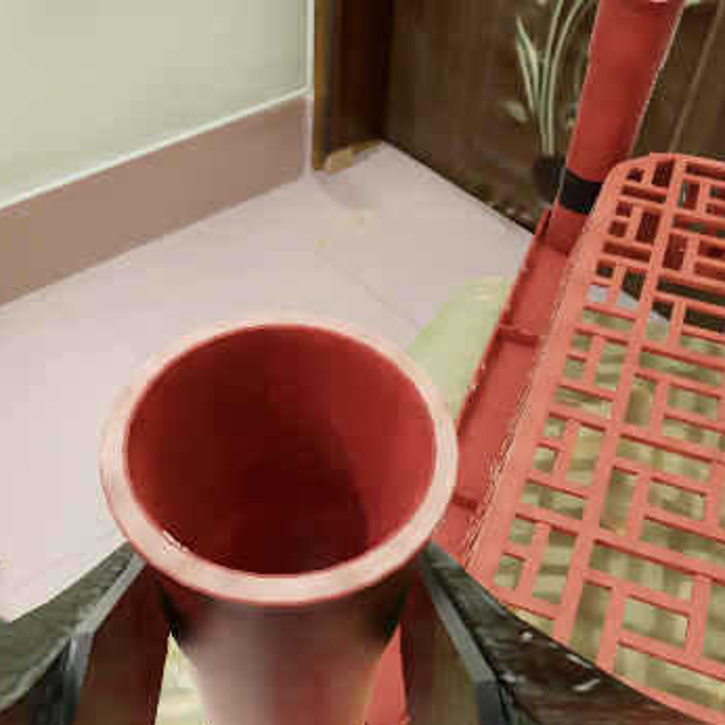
The arm's lateral step to align the jaws with the red lattice rack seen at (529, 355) is 5.0 in right.
Measured along the approach axis, the fingertips are short of the red lattice rack by 10.9 in.
